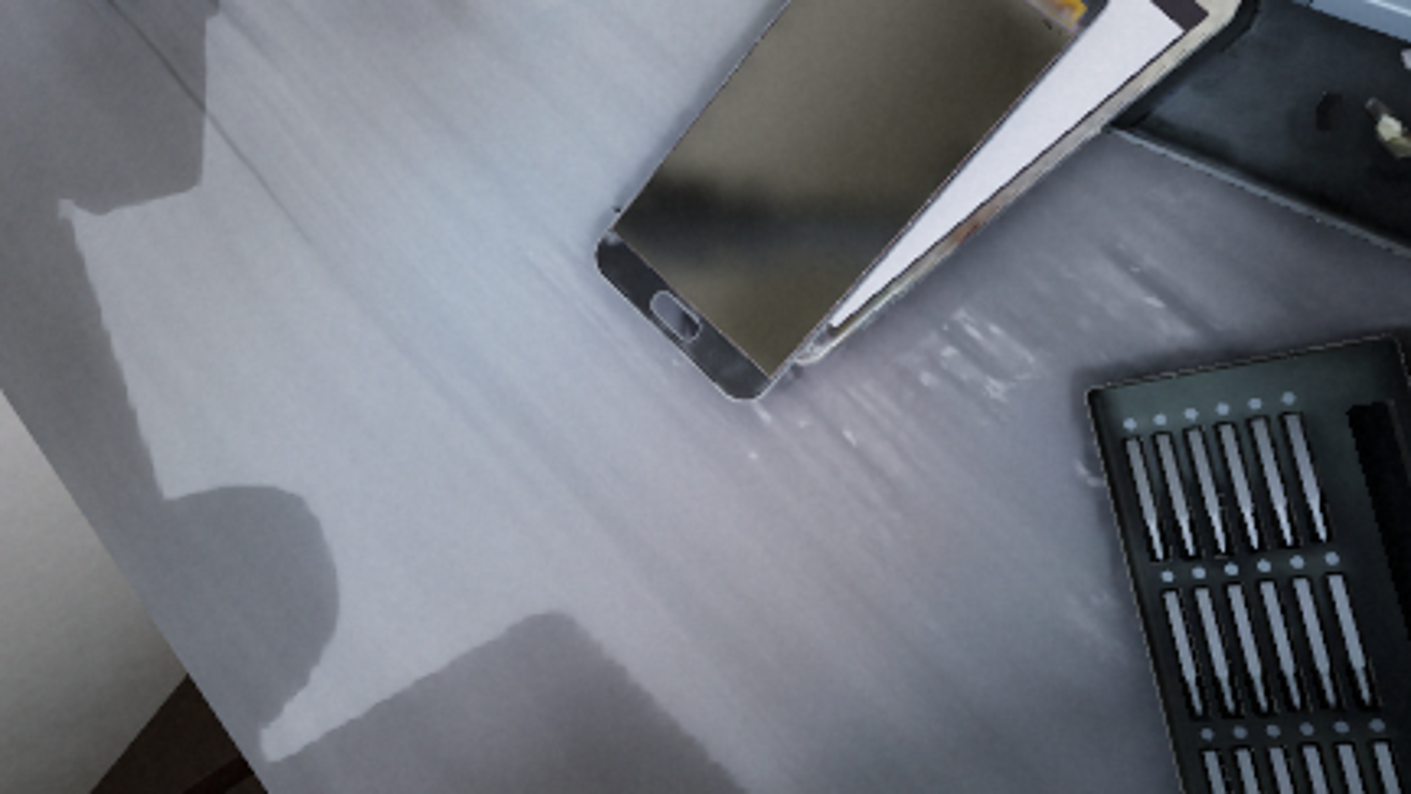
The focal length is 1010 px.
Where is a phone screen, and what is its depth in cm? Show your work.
Pixel: (939, 53)
Edge pixels: (755, 40), (936, 202)
Apparent span = √((936 − 755)² + (202 − 40)²) = 243 px
True span ≈ 6.7 cm
Distance from the camera = focal length × true span ÷ apparent span = 1010 × 6.7 ÷ 243 = 27.8 cm
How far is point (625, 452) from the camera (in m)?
0.299
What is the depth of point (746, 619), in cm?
28.2
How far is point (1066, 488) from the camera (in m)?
0.250
